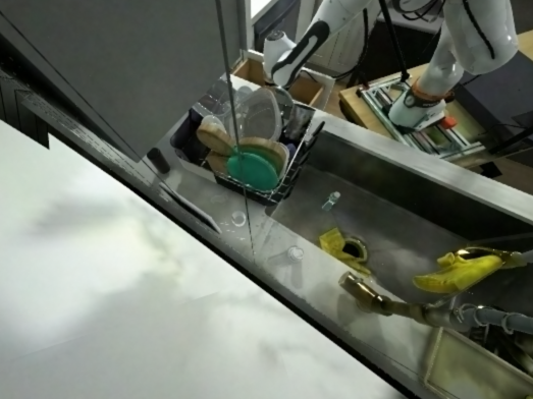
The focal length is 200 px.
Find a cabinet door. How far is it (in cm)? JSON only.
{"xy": [243, 14], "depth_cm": 35.3}
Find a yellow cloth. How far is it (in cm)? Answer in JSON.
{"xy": [467, 271], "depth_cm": 36.1}
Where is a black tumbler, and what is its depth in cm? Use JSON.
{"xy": [160, 162], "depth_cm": 66.8}
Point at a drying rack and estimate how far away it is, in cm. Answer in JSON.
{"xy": [283, 187], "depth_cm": 67.1}
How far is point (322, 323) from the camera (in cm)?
51.5
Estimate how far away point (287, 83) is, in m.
0.78
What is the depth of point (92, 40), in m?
0.20
